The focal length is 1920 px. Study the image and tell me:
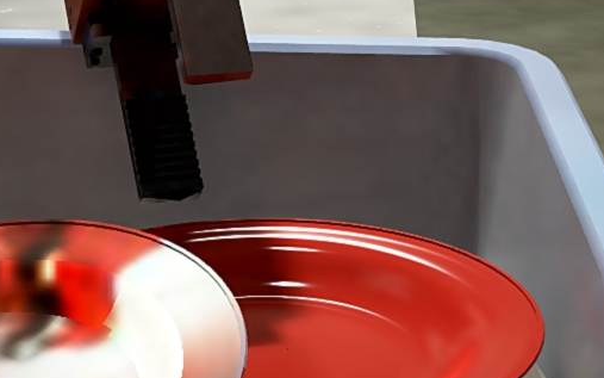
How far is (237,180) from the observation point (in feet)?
2.748

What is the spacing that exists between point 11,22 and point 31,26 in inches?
1.06

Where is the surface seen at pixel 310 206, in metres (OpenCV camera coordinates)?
(0.004, 0.008, 0.841)

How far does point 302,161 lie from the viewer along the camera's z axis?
836 mm

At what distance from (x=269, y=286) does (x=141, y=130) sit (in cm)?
8.7

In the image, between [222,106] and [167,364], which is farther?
[222,106]

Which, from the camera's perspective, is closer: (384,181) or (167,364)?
(167,364)

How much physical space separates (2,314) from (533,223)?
21.8 centimetres

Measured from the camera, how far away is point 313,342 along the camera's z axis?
66.0 centimetres

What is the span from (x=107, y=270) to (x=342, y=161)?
0.811 feet

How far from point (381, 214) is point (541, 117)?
0.121 m

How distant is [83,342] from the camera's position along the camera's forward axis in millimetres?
593

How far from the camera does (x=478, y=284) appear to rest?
670 millimetres

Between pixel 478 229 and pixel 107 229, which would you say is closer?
pixel 107 229

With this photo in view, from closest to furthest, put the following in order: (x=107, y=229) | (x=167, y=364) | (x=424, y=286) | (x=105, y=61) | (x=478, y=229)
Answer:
1. (x=167, y=364)
2. (x=107, y=229)
3. (x=424, y=286)
4. (x=105, y=61)
5. (x=478, y=229)

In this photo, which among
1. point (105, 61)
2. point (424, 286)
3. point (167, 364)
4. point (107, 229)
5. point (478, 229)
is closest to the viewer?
point (167, 364)

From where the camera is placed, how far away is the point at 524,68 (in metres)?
0.799

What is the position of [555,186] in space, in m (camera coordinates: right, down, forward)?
(0.092, -0.001, 0.694)

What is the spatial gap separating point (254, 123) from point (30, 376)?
0.269 meters

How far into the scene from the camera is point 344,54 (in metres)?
0.823

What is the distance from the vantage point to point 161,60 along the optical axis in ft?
2.496

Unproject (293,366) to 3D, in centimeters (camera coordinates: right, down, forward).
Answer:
(-0.3, 5.9, 64.2)

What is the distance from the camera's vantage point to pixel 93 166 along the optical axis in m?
0.835
